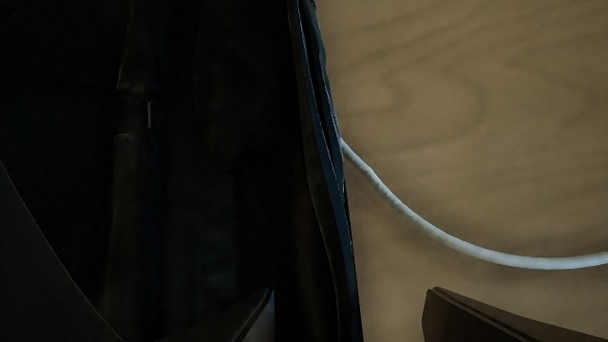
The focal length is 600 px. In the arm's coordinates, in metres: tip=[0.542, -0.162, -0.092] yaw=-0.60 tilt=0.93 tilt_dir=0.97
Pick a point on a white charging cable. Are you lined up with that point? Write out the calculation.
White charging cable: pixel (351, 155)
Spot straight below the gripper: (347, 304)
Offset right in the picture ~ 0.003 m
Offset up in the picture ~ 0.042 m
Picture right, in the arm's axes = (cos(yaw), sin(yaw)) = (cos(-0.60), sin(-0.60)) = (0.825, -0.565)
Picture up, in the arm's axes = (-sin(yaw), cos(yaw)) = (0.565, 0.825)
Move = offset right * picture right + offset up * picture up = 0.003 * (0.825, -0.565) + 0.042 * (0.565, 0.825) = (0.026, 0.033) m
New position = tip + move = (0.542, -0.162) + (0.026, 0.033) = (0.568, -0.129) m
Length of the move = sqrt(0.026**2 + 0.033**2) = 0.042 m
Lined up (within 0.02 m)? 0.042 >= 0.02, so no
